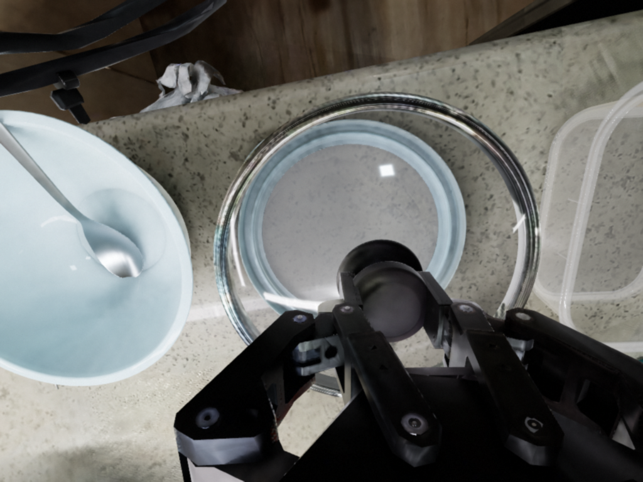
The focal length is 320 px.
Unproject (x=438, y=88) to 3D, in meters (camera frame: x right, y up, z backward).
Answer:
(0.090, 0.117, -0.244)

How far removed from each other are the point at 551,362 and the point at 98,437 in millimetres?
441

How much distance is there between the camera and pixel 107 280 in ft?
0.936

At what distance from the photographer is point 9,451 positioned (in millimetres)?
359

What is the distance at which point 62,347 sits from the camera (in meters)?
0.246

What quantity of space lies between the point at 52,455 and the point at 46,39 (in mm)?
461

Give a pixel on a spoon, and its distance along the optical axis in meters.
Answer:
[127,252], 0.280 meters

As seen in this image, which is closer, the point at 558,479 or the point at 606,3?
the point at 558,479

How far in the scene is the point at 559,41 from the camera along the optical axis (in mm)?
235

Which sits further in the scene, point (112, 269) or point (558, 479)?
point (112, 269)

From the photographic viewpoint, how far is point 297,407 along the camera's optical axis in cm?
33.8

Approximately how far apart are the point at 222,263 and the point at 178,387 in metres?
0.217

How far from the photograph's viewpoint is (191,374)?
326 mm

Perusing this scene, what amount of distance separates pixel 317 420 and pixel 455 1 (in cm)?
117.1

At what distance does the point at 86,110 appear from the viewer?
0.615 m

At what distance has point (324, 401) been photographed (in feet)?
1.100

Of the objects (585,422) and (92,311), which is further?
(92,311)

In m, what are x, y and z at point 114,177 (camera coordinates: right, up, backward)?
(-0.167, 0.051, -0.256)
